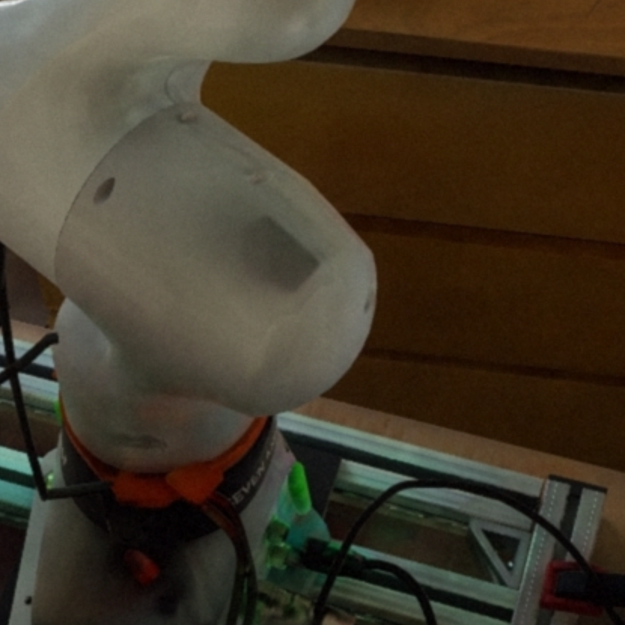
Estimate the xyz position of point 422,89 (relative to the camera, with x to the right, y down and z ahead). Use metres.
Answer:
(0.082, -0.167, 1.427)

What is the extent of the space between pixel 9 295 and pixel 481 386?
528 millimetres

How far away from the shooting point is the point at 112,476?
101.3 cm

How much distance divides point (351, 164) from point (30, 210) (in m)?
0.693

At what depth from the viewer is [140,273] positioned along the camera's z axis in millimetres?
828

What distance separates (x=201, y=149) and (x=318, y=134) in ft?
2.166

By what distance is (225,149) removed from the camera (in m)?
0.845

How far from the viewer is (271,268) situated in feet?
2.671

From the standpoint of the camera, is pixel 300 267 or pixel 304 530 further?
pixel 304 530

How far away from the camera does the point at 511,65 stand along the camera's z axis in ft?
4.649

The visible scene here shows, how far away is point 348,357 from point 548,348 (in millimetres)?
918

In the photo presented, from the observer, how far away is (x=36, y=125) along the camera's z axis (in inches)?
33.21

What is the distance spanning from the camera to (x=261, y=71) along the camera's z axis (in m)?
1.434

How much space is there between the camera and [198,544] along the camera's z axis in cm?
105.4

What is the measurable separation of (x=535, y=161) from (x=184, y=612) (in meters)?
0.570

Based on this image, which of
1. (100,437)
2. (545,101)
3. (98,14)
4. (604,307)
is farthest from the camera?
(604,307)

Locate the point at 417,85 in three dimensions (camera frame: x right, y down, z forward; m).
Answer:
(0.079, -0.170, 1.423)

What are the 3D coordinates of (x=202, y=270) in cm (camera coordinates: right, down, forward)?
(-4.7, -1.8, 81.7)

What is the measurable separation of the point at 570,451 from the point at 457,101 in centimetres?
59.1

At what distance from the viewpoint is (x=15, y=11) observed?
867 millimetres

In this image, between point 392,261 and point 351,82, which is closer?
point 351,82

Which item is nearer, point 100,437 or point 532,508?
point 100,437

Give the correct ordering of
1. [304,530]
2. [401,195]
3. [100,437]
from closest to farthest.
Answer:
[100,437] < [304,530] < [401,195]
